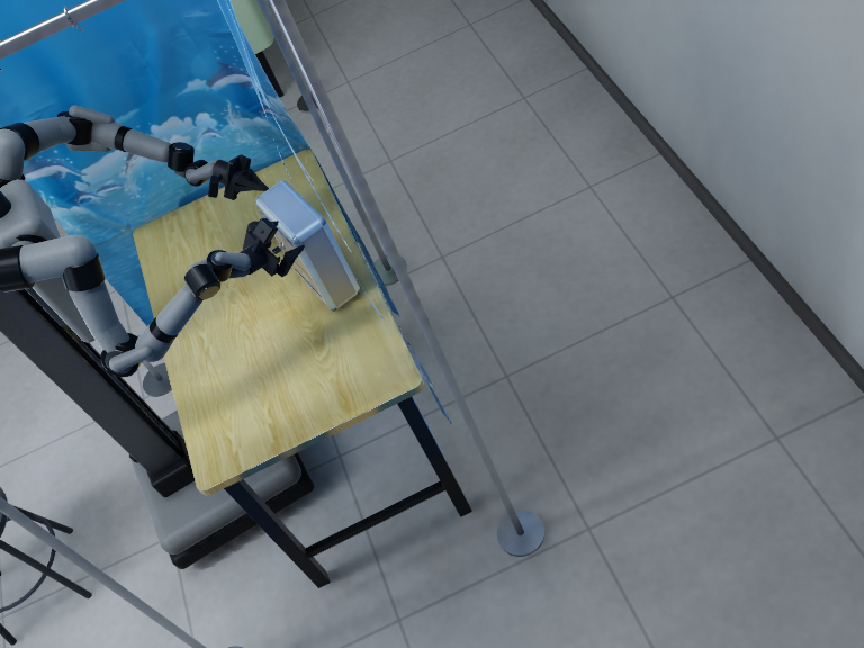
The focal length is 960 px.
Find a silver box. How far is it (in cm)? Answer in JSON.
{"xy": [331, 270], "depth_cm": 240.0}
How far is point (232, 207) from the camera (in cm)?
284.7
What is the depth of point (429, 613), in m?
2.734
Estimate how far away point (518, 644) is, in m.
2.617
